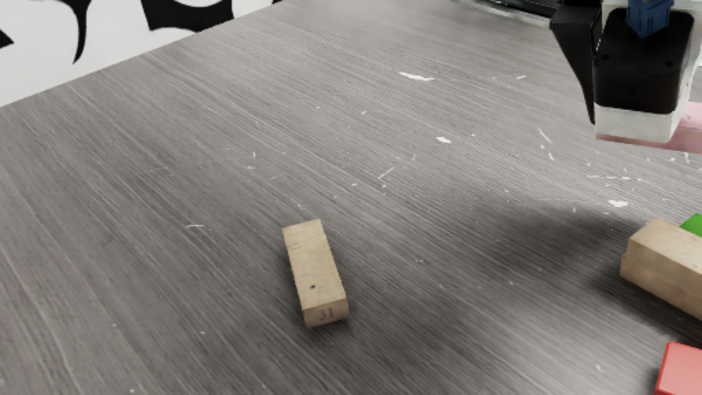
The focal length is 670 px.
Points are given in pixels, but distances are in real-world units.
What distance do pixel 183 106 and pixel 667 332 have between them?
0.44 metres

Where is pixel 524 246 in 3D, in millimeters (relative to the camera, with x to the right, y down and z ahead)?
(102, 29, 391)

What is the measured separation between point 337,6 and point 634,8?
21.77 inches

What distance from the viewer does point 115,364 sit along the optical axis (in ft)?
1.18

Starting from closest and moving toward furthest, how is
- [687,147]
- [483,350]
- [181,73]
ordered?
[483,350], [687,147], [181,73]

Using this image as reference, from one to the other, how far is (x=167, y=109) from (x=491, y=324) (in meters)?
0.38

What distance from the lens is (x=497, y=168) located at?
460 millimetres

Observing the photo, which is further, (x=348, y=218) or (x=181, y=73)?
(x=181, y=73)

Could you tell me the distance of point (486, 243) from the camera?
15.66 inches

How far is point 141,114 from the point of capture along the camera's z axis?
1.970 feet

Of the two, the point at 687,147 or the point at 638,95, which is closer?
the point at 638,95

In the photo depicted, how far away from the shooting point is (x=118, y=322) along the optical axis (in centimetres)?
38.4

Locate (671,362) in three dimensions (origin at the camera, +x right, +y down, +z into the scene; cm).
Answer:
(14.1, 7.3, 29.4)

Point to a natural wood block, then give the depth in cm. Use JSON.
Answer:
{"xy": [309, 280], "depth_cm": 37.0}

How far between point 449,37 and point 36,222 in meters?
0.40

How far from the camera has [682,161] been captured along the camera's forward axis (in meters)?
0.44

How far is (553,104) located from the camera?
1.703ft

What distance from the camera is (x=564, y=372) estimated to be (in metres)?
0.32
